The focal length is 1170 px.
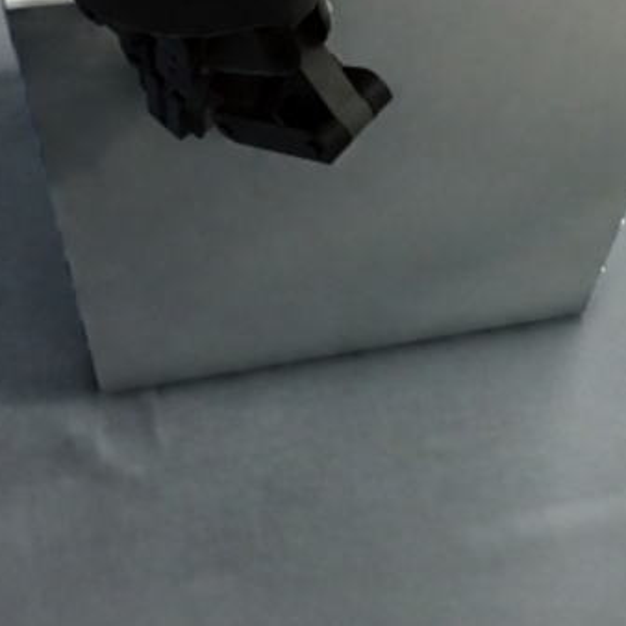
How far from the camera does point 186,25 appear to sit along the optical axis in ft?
0.821

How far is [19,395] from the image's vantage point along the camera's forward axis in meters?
0.567

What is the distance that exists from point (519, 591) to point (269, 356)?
16.1cm

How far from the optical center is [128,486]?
54.4 cm

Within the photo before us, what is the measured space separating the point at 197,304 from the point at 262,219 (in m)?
0.063

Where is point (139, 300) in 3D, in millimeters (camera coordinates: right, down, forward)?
(-73, -6, 506)

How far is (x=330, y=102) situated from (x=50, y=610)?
1.006 feet

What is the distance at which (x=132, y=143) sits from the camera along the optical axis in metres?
0.420

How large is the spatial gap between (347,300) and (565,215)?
107 millimetres

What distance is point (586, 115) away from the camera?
45.8 cm

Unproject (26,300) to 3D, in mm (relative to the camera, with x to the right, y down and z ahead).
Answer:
(-142, -7, 595)

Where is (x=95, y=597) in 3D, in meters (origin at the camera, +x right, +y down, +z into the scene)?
(-0.093, 0.122, 0.517)

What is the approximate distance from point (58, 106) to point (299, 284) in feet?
0.517

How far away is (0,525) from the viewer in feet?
1.749

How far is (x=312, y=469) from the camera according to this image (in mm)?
551

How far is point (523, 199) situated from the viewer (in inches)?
19.66

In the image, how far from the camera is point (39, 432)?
55.7 cm
